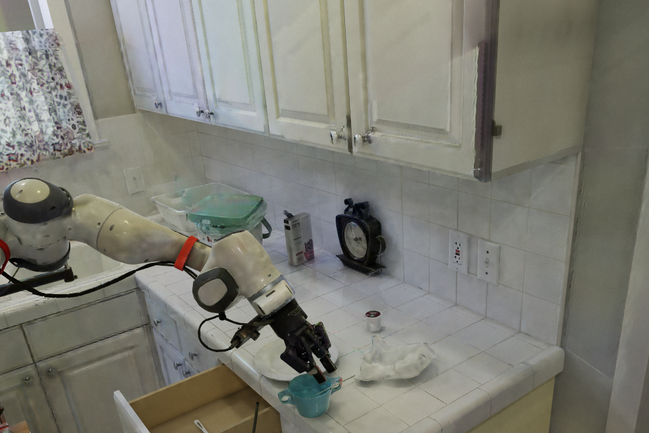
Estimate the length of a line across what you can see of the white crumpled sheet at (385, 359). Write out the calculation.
Real size ≈ 15.3 cm
Edge pixels: (363, 356), (426, 366)
Apparent size = √((426 - 363)² + (366 - 356)²) = 64 px
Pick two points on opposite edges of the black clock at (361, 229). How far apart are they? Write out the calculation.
Real size ≈ 23.7 cm
Edge pixels: (361, 202), (361, 272)
Apparent size = 272 - 202 = 70 px
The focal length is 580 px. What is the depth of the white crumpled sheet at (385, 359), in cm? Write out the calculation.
Depth = focal length × real size / apparent size = 580 × 15.3 / 64 = 138.7 cm
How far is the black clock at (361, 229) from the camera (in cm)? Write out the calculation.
Depth = focal length × real size / apparent size = 580 × 23.7 / 70 = 196.4 cm
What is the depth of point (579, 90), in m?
1.154
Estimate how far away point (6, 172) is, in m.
2.336
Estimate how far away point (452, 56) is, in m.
1.041
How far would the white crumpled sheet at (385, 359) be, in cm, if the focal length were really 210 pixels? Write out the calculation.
Depth = focal length × real size / apparent size = 210 × 15.3 / 64 = 50.2 cm
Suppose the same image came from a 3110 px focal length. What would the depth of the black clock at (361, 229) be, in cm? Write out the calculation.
Depth = focal length × real size / apparent size = 3110 × 23.7 / 70 = 1053.0 cm
